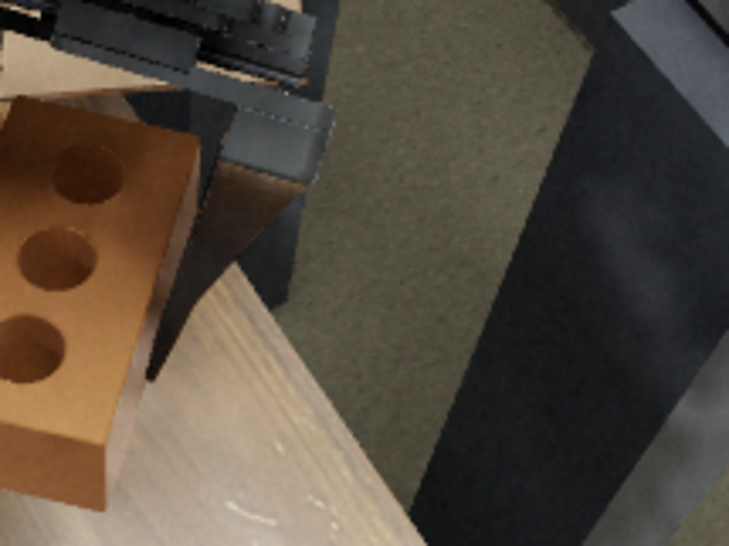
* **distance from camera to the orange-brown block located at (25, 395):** 0.37 meters.
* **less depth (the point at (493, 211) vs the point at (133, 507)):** The point at (133, 507).
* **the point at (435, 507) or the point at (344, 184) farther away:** The point at (344, 184).
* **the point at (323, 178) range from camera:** 1.80 meters.
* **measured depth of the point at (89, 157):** 0.43 meters.
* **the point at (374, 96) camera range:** 1.87 meters.
